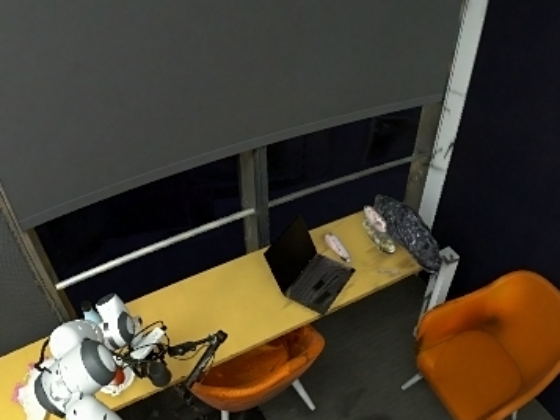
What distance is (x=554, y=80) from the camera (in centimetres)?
167.0

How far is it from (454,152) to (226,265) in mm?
1297

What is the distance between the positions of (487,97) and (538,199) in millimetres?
537

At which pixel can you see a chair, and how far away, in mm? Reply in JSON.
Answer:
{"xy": [480, 365], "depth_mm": 2008}

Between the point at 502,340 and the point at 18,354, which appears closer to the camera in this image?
the point at 18,354

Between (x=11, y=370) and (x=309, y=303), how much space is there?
131.4cm

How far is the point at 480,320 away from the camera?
7.142 ft

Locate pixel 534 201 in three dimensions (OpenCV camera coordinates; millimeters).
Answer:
(1153, -64, 1959)

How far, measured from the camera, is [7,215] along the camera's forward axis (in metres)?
1.52

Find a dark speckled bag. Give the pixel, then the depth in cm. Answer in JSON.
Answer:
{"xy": [413, 242], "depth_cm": 203.5}

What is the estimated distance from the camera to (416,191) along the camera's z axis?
9.091ft

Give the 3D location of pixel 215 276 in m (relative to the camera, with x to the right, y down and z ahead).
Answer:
(-0.287, 0.289, 2.079)

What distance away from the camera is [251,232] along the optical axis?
2304 mm

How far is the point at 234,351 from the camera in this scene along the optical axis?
177.7cm

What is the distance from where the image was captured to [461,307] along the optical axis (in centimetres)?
209.9

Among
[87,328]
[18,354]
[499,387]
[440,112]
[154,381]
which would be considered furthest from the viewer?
[440,112]

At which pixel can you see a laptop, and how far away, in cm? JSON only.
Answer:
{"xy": [305, 267], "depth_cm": 209.1}

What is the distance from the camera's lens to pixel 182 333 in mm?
1851

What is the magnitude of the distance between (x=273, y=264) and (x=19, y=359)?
1.17 m

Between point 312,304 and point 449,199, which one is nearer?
point 312,304
